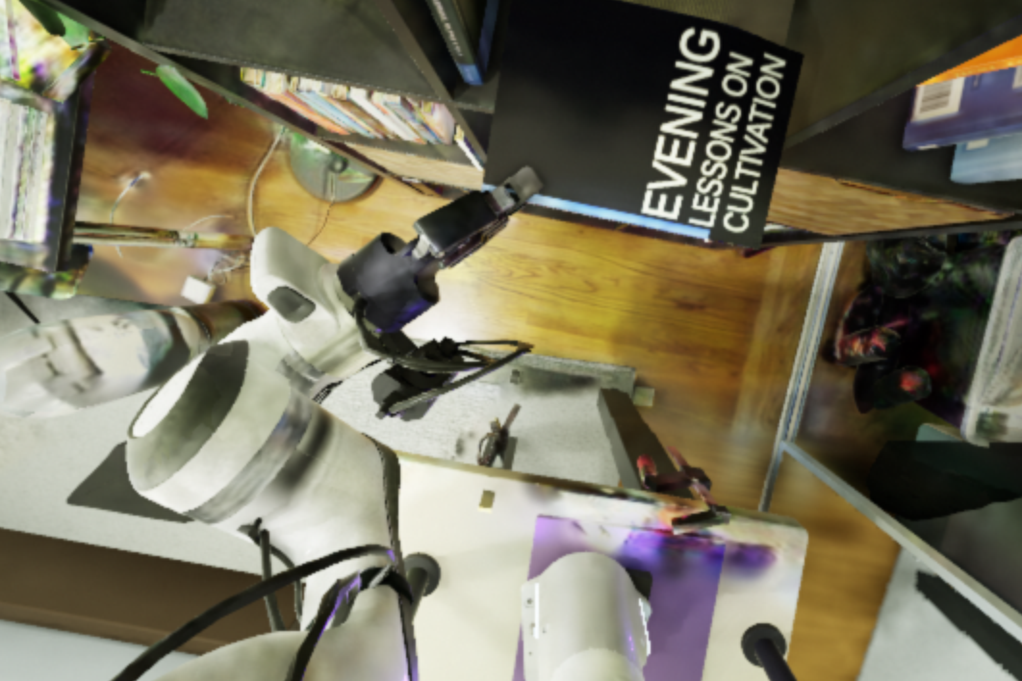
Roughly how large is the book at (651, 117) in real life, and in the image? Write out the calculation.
Real size ~ 23.4 cm
Opposite edges: (498, 85), (783, 145)
Apparent size = sqrt((783 - 498)**2 + (145 - 85)**2) = 291 px
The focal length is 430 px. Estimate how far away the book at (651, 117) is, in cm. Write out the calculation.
Distance = focal length * real size / apparent size = 430 * 23.4 / 291 = 34.6 cm
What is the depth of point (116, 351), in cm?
104.4
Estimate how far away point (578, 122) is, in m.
0.337
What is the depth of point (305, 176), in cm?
153.0
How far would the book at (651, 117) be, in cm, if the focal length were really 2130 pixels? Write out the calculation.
Distance = focal length * real size / apparent size = 2130 * 23.4 / 291 = 171.3 cm
